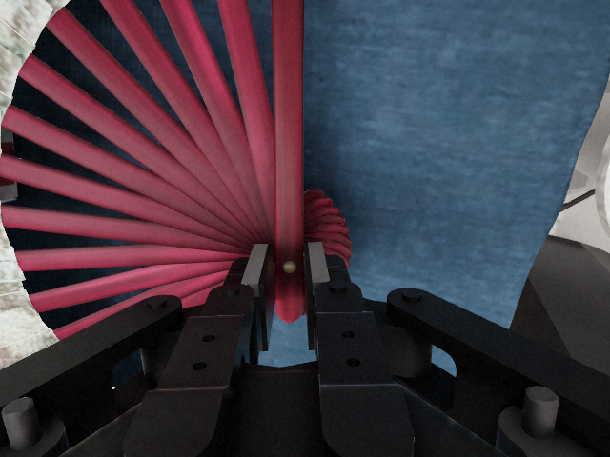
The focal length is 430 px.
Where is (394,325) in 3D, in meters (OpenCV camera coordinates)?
(0.022, 0.024, 0.106)

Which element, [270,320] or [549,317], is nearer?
[270,320]

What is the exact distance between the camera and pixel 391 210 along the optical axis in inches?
7.05

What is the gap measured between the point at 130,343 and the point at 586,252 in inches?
31.05

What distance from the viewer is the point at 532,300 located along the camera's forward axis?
0.503 m

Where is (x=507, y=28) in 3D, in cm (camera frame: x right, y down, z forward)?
(6.9, -6.9, 15.0)

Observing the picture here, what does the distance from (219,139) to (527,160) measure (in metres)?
0.112

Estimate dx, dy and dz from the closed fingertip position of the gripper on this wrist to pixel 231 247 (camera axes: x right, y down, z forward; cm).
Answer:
(-2.4, -0.9, 1.7)

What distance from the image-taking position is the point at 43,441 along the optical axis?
7.6 centimetres

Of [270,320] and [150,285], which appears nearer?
[270,320]

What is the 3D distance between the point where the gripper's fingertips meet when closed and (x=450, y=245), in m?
0.069

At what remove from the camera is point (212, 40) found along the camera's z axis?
0.179 meters

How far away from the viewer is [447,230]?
0.175 meters

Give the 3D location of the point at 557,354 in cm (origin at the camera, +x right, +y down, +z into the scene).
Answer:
(4.9, 2.4, 8.5)

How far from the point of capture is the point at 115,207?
163 mm

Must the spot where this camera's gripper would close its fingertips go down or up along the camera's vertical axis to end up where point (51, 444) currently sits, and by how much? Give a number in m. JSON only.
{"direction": "down", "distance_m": 0.021}

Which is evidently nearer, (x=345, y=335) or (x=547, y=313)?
(x=345, y=335)

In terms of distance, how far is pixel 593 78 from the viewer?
14.8 centimetres

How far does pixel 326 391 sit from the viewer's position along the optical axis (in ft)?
0.213

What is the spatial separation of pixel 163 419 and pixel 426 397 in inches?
2.60

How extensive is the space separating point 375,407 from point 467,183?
0.126 m

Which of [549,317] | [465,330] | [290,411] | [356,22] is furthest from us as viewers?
[549,317]

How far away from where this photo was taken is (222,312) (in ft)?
0.341

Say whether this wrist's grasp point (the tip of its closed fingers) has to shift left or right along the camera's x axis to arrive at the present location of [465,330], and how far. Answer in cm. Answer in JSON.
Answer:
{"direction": "right", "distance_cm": 4.0}

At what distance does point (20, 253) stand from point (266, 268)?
0.366 feet

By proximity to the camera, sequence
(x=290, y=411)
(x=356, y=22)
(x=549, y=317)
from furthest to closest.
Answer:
1. (x=549, y=317)
2. (x=356, y=22)
3. (x=290, y=411)

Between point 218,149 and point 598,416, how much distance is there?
12.5 cm
